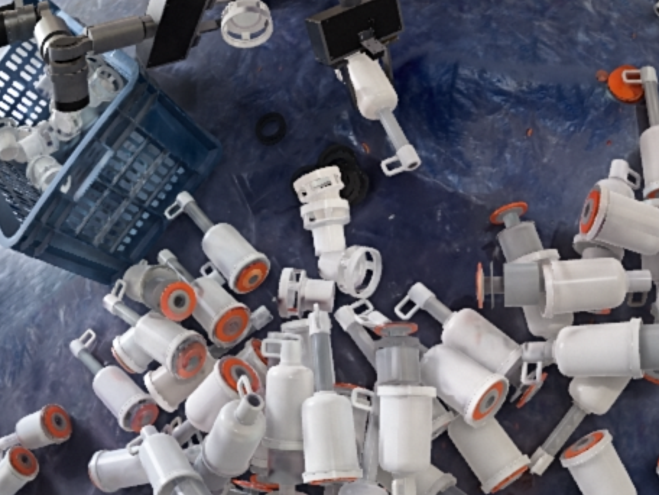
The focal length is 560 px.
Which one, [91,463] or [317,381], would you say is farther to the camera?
[91,463]

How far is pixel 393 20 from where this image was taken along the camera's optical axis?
2.957 ft

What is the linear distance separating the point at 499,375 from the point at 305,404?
0.881 ft

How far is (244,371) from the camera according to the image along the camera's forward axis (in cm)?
83.9

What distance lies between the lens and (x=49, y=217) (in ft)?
2.91

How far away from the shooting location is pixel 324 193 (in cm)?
93.7

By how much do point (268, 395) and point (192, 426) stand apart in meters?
0.17

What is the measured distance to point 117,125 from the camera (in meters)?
0.87

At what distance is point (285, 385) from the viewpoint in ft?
2.57

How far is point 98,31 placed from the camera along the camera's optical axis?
2.295 ft

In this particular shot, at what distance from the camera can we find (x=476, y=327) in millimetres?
798

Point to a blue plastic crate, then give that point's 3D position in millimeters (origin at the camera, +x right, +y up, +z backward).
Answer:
(109, 225), at (-412, 43, -999)

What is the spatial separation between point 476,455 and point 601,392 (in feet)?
0.66

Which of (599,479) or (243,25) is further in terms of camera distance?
(243,25)

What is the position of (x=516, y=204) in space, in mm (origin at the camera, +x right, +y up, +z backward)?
(289, 67, -839)

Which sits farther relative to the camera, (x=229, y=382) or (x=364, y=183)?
(x=364, y=183)

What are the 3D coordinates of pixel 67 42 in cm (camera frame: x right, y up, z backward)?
(-36.0, 27.8, -68.0)

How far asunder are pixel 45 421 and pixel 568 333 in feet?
3.21
